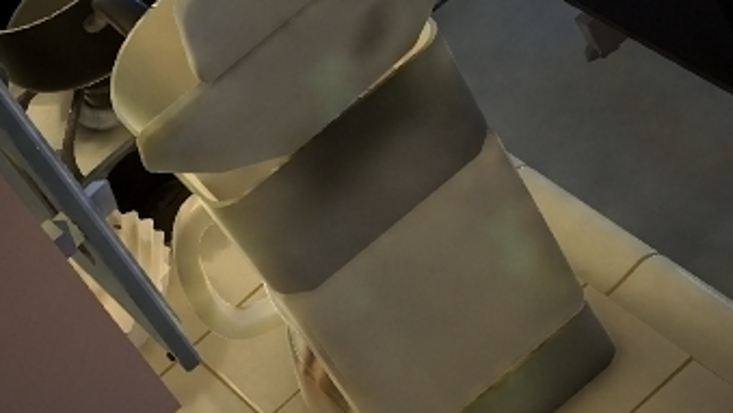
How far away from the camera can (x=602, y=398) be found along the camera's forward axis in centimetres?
157.9

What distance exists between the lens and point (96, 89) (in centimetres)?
207.0

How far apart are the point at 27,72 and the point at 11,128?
105.1cm

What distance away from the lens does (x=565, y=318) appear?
5.104ft

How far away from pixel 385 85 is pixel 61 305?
1.447ft

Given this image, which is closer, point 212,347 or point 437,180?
point 437,180

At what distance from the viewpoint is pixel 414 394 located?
152.0 cm

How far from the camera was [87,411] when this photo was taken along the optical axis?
102.4 centimetres

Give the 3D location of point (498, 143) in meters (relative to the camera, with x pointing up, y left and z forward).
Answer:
(0.037, -0.078, 1.467)

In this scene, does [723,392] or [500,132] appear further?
[500,132]

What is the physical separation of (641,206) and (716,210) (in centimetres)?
10.4

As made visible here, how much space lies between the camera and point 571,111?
10.480 ft

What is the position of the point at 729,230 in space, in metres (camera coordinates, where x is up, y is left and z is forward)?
(-0.028, -0.430, 2.930)

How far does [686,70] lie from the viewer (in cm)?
315.1

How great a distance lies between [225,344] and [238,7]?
0.556 m

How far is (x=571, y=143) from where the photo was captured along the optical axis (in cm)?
315.3

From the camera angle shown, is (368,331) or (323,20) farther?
(368,331)

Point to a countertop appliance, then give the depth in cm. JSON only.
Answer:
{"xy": [450, 299], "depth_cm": 150.0}
